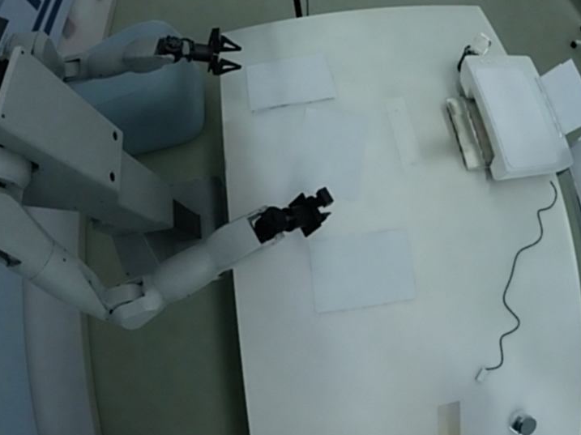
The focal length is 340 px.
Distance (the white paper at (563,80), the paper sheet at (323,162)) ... 89.2 cm
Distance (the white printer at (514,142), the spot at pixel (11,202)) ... 129.3 cm
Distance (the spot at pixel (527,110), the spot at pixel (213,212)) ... 139.8 cm
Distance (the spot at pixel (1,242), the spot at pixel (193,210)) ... 117.3 cm
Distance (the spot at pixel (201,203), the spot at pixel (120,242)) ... 44.2 cm
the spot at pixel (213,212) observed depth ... 162.0 cm
